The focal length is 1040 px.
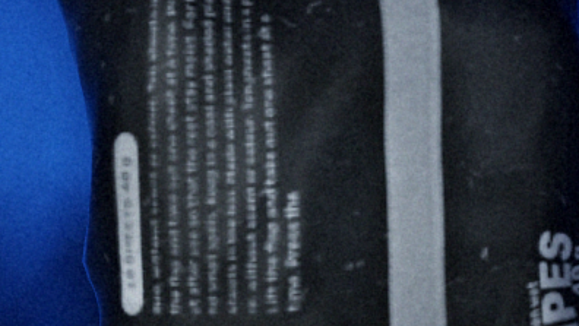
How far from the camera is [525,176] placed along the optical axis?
0.14m

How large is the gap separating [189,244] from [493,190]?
0.136 ft

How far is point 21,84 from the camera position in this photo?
0.544ft

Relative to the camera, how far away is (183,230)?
0.14 metres

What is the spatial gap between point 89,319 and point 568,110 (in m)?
0.08

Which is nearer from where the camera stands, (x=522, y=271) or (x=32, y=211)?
(x=522, y=271)

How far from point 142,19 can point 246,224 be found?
0.099 feet

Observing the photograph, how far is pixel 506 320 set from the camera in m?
0.14

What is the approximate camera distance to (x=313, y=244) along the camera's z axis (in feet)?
0.45

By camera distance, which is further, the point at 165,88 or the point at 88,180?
the point at 88,180

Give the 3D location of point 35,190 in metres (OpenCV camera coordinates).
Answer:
(-0.040, 0.004, 0.166)

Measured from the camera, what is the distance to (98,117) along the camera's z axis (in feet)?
0.47

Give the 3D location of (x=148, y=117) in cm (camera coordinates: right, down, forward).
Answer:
(-1.8, -0.6, 13.7)

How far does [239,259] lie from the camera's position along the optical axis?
0.450 feet

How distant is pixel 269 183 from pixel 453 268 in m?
0.03

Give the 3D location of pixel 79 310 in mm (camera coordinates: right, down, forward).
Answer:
(-33, 23, 167)

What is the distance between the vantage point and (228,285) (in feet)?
0.45

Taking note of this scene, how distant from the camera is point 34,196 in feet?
0.54

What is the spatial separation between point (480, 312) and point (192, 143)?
1.76 inches

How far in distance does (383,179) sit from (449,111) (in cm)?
1.3

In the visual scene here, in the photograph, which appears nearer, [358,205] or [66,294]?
[358,205]
